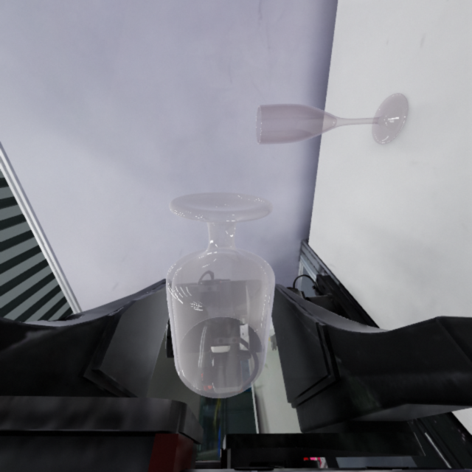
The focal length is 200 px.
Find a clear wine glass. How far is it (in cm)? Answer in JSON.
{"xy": [203, 310], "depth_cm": 9.6}
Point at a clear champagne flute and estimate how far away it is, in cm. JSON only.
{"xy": [279, 122], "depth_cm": 28.7}
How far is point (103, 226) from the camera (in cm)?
67.2
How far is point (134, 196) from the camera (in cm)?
63.7
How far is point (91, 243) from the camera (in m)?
0.695
